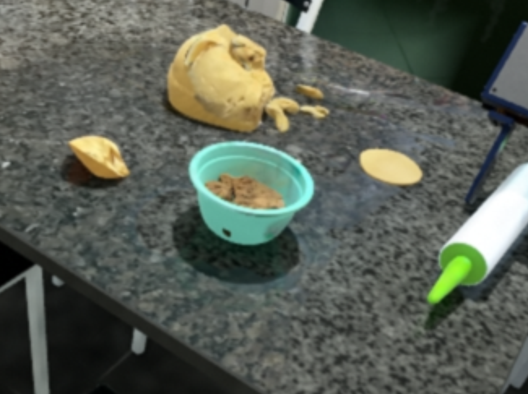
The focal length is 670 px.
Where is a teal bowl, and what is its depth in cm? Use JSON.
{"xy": [301, 184], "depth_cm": 65.0}
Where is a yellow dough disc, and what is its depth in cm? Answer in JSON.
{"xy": [392, 169], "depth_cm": 79.6}
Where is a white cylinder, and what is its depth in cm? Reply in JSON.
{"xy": [502, 211], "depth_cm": 67.7}
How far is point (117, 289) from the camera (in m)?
0.580
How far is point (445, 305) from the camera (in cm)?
62.8
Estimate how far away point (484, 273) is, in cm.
62.9
